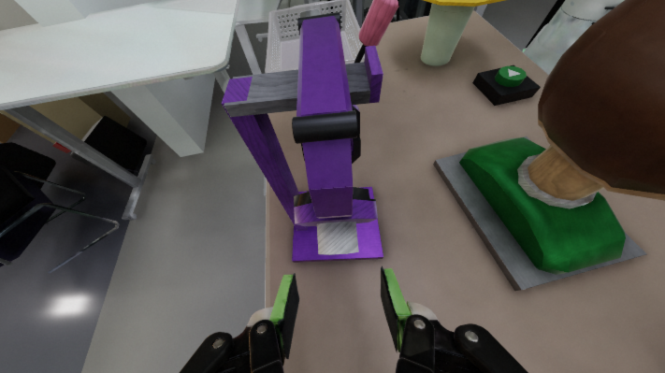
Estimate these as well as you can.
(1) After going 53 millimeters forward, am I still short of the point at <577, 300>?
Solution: Yes
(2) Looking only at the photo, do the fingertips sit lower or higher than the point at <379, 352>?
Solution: Higher
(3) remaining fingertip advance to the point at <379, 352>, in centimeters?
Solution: Approximately 6.8 centimeters
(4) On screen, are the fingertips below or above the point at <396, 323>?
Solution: Above
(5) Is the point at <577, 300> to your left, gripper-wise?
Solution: No
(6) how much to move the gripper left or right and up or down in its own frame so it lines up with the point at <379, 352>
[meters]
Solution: Right: 0.052 meters, down: 0.149 meters
